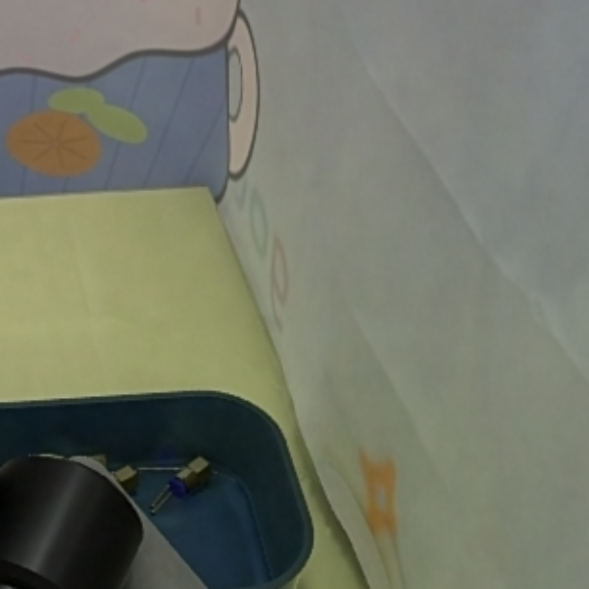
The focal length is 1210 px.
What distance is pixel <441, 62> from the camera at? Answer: approximately 573 mm
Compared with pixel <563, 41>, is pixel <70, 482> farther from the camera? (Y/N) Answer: N
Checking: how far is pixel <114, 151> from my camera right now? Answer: approximately 1140 mm
